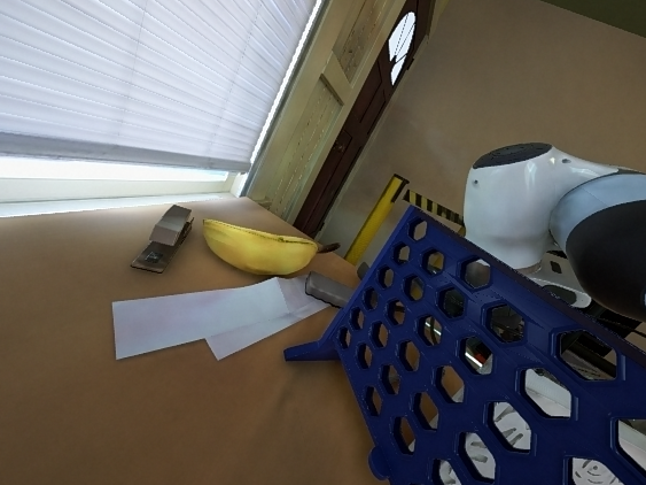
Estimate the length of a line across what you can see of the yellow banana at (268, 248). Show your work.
Physical span ≈ 7.3 cm
Opposite edges: (264, 274), (271, 234)
Apparent span = √((271 - 264)² + (274 - 234)²) = 41 px
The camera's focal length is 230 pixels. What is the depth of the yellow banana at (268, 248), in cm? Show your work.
Distance from the camera = focal length × physical span / apparent span = 230 × 7.3 / 41 = 41.0 cm
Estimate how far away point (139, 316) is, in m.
0.25
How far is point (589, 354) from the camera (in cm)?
130.6
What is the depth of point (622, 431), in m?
0.20
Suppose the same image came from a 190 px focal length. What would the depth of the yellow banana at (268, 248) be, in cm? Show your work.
Distance from the camera = focal length × physical span / apparent span = 190 × 7.3 / 41 = 33.8 cm
